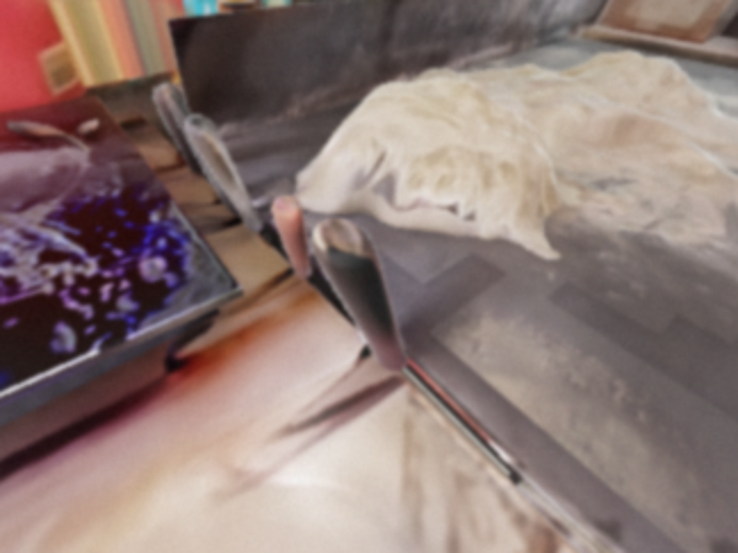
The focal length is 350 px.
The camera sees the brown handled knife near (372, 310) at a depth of 179 mm.
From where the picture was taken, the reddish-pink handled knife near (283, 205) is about 207 mm away.
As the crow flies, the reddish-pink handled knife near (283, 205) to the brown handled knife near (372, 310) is 86 mm.
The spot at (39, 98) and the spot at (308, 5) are 359 mm apart.
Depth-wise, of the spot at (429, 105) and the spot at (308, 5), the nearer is the spot at (429, 105).
